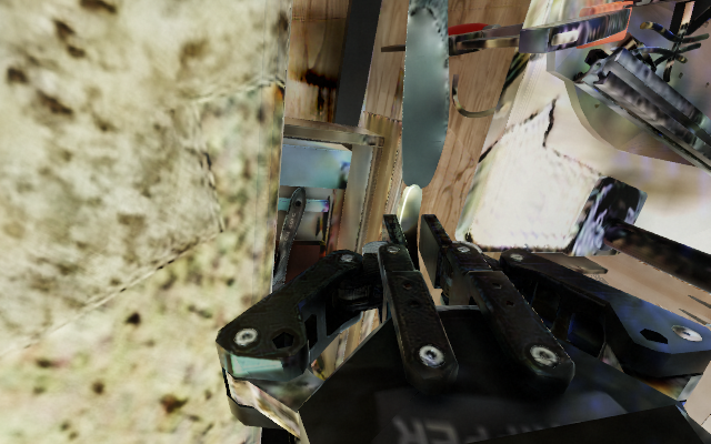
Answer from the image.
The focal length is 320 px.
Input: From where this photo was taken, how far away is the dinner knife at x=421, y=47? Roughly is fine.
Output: The camera is 5 in from the dinner knife at x=421, y=47.
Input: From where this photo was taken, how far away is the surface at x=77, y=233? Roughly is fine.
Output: The camera is 5 in from the surface at x=77, y=233.
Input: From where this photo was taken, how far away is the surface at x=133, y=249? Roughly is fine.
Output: The camera is 5 in from the surface at x=133, y=249.
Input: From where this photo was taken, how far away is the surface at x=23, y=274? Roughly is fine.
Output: The camera is 5 in from the surface at x=23, y=274.
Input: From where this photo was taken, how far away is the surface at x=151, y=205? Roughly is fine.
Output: The camera is 5 in from the surface at x=151, y=205.
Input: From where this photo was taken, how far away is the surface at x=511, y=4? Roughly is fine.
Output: The camera is 42 in from the surface at x=511, y=4.
